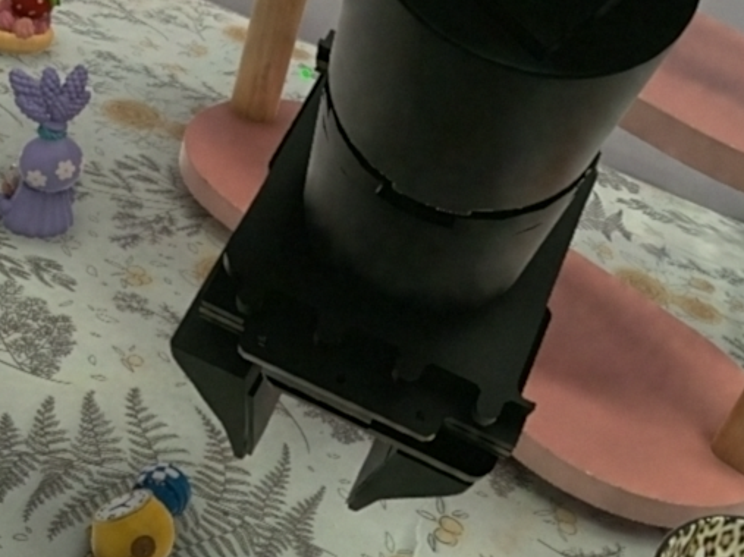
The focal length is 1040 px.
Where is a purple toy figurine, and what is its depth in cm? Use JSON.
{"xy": [30, 207], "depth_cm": 53.6}
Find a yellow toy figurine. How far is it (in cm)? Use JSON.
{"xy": [128, 535], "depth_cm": 36.8}
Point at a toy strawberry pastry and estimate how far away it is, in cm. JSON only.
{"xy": [19, 21], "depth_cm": 70.1}
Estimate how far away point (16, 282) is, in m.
0.51
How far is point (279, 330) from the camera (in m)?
0.24
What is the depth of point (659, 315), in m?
0.61
